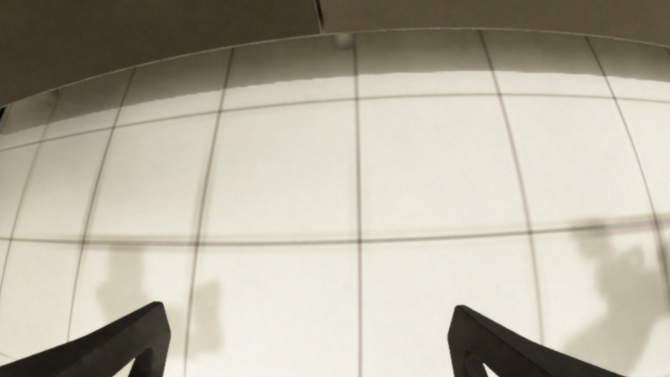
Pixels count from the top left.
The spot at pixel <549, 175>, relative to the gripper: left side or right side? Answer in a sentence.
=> For the spot at pixel <549, 175>, it's right.
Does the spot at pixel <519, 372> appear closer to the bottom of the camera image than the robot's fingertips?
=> Yes.
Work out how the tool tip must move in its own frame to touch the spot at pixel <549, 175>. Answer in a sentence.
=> Measured from the fingertips in the gripper's own frame, the spot at pixel <549, 175> lies 29.6 centimetres right, 6.4 centimetres down and 30.8 centimetres forward.
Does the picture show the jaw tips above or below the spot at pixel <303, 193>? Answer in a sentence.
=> The jaw tips appear below the spot at pixel <303, 193> in the picture.
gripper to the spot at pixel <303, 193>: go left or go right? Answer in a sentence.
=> I'd say left.
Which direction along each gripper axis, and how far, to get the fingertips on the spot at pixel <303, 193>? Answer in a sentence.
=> The gripper should go 1.5 centimetres left, 10.0 centimetres down and 34.3 centimetres forward.
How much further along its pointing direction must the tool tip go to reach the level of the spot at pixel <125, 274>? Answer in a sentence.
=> I'd say 29.9 centimetres.
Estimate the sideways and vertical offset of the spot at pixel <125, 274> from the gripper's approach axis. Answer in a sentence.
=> In the end effector's frame, pointing the fingers straight at the spot at pixel <125, 274> calls for a shift of 25.9 centimetres left and 19.6 centimetres down.
